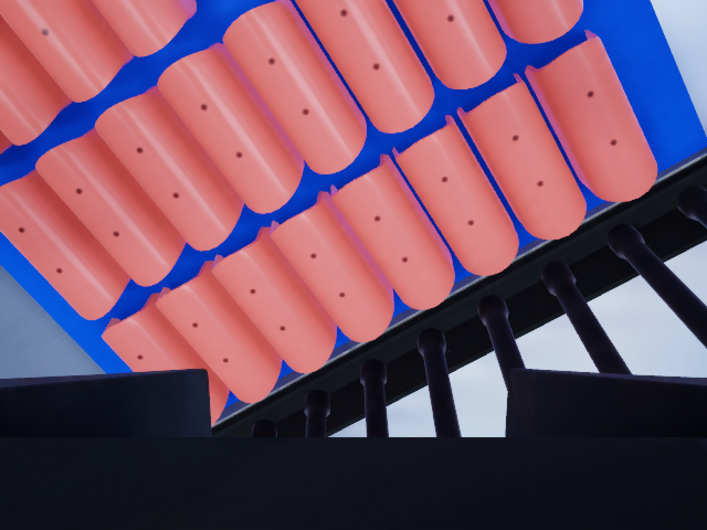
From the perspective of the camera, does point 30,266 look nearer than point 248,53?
No

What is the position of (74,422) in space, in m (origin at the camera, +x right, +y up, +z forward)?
(-0.026, -0.015, 0.065)

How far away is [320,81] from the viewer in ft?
0.967

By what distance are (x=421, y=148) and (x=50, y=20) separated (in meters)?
0.162

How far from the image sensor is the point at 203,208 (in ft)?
1.037

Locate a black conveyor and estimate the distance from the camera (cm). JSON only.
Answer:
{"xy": [651, 269], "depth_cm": 32.6}

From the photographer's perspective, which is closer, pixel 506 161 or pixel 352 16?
pixel 352 16

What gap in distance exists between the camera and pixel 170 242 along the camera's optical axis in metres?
0.332

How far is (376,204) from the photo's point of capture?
1.034 feet

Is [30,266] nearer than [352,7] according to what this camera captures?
No

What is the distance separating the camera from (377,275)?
0.352m

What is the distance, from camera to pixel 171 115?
313 mm

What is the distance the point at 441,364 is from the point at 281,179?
0.133 metres

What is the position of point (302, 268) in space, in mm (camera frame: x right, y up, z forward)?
(-25, -2, 332)

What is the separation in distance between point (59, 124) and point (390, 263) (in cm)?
17.2

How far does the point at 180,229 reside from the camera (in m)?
0.323

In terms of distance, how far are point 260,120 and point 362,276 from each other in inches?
3.52

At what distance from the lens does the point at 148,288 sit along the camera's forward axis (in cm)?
37.0
